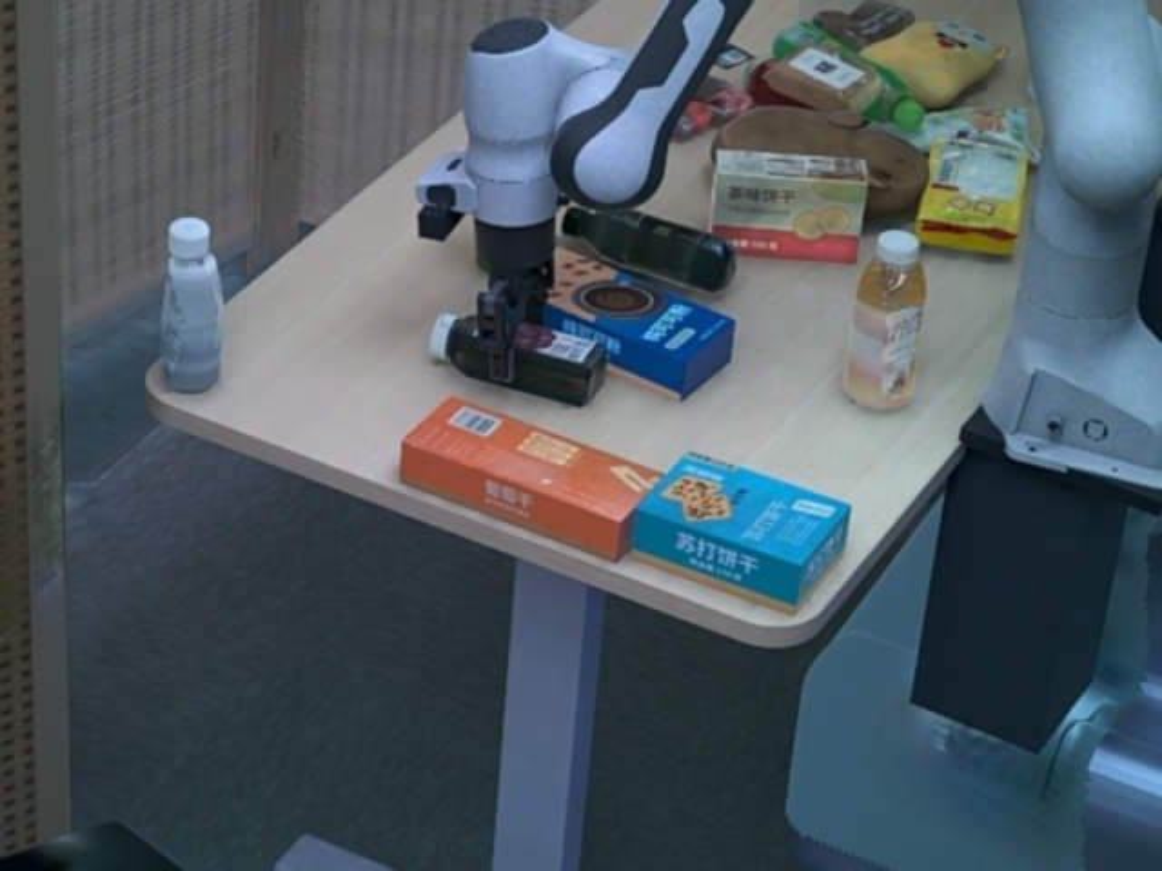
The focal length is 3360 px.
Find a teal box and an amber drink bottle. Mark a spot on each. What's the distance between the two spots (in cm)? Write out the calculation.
Teal box: at (779, 534), depth ≈ 290.8 cm
Amber drink bottle: at (868, 383), depth ≈ 315.9 cm
Difference across the image ≈ 16.7 cm
Depth difference = 315.9 - 290.8 = 25.1 cm
Straight-line distance = √(difference across the image² + depth difference²) = √(16.7² + 25.1²) = 30.1 cm
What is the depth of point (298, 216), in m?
4.626
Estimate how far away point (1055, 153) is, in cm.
290.7
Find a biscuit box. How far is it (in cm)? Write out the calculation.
Pixel: (796, 211)
Opposite edges: (712, 201), (862, 212)
Span in pixels = √((862 - 712)² + (212 - 201)²) = 150 px
Actual span ≈ 15.1 cm
Distance from the camera = focal length · actual span / span in pixels = 3360 · 15.1 / 150 = 338.2 cm
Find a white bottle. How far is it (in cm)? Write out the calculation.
Pixel: (187, 293)
Opposite edges: (161, 320), (222, 323)
Span in pixels = √((222 - 161)² + (323 - 320)²) = 61 px
Actual span ≈ 5.6 cm
Distance from the camera = focal length · actual span / span in pixels = 3360 · 5.6 / 61 = 308.5 cm
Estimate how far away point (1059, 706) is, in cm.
331.1
